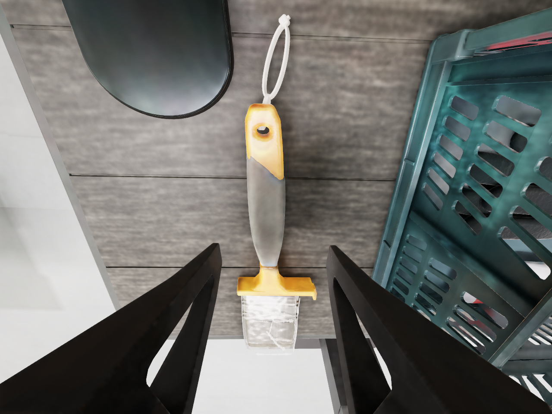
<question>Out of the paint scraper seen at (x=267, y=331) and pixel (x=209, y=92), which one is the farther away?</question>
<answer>paint scraper seen at (x=267, y=331)</answer>
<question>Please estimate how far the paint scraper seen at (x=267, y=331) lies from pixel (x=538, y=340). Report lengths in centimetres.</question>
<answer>20.8</answer>
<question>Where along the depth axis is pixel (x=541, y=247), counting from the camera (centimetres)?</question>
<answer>8.0</answer>
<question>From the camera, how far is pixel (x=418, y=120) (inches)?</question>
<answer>5.3</answer>
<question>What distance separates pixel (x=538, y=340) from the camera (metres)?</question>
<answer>0.167</answer>
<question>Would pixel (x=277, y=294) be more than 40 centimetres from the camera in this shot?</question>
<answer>no</answer>
